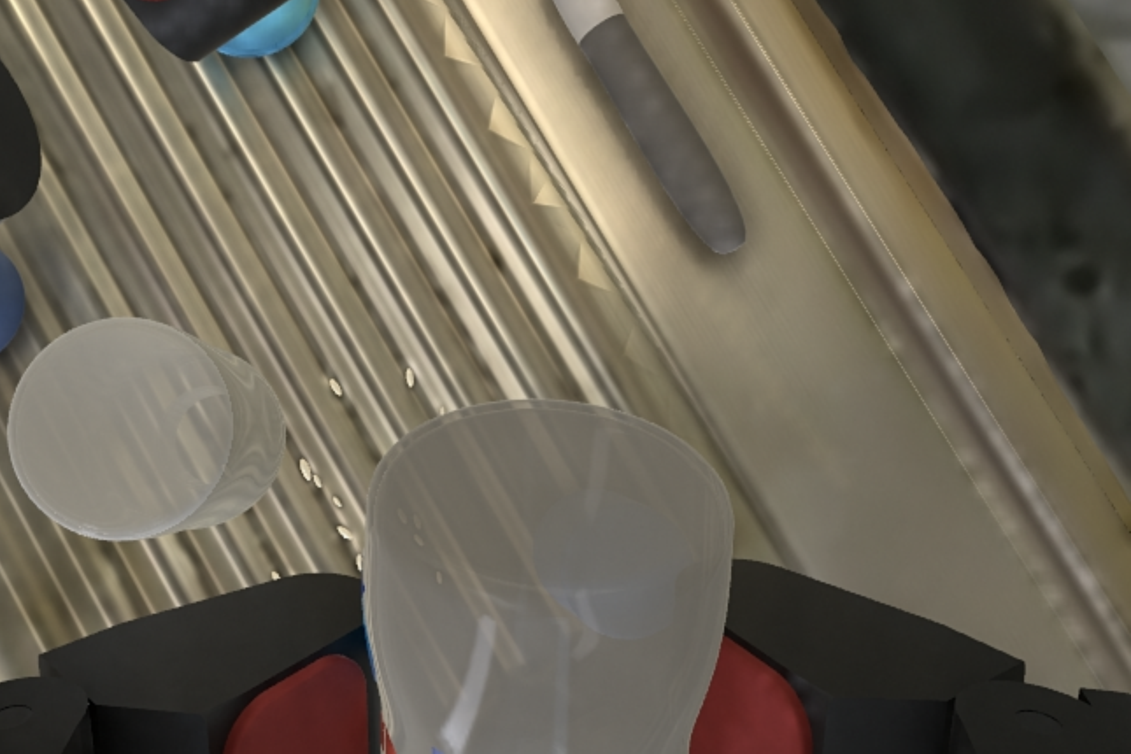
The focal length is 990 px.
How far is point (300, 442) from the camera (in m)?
0.338
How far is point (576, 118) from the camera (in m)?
0.347
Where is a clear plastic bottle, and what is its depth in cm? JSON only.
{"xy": [602, 597], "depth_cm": 13.1}
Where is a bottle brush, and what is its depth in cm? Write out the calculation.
Position in the image: (609, 42)
Opposite edges: (629, 131), (679, 101)
Apparent span = √((679 − 629)² + (131 − 101)²) = 58 px
Real span ≈ 1.9 cm
Depth = focal length × real span / apparent span = 990 × 1.9 / 58 = 32.4 cm
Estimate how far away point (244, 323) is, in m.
0.340
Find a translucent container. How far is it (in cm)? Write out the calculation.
Position in the image: (113, 393)
Opposite edges: (146, 319), (146, 538)
Apparent span = 538 − 319 = 219 px
Real span ≈ 5.1 cm
Depth = focal length × real span / apparent span = 990 × 5.1 / 219 = 23.1 cm
